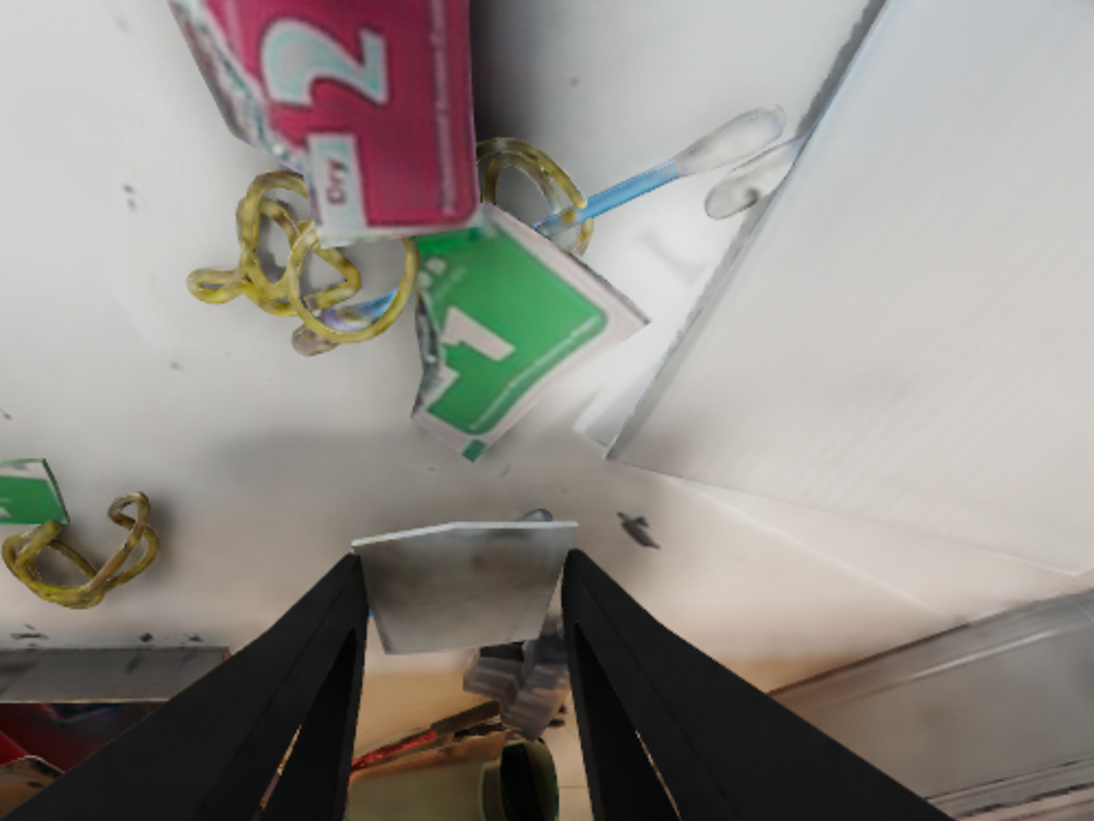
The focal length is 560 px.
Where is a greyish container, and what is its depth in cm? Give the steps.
Position in the image: (968, 684)
Edge pixels: (1022, 604), (1052, 794)
Span in pixels = √((1052 − 1022)² + (794 − 604)²) = 192 px
Physical span ≈ 4.9 cm
Depth = focal length × physical span / span in pixels = 560 × 4.9 / 192 = 14.3 cm
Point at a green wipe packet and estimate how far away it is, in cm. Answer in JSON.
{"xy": [509, 311], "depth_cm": 9.3}
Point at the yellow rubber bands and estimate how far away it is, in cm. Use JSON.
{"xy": [99, 586], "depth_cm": 13.2}
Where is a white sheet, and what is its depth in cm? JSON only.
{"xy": [1086, 319], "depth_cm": 10.0}
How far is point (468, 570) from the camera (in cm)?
11.3
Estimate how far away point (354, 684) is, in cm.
10.4
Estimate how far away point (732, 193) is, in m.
0.083
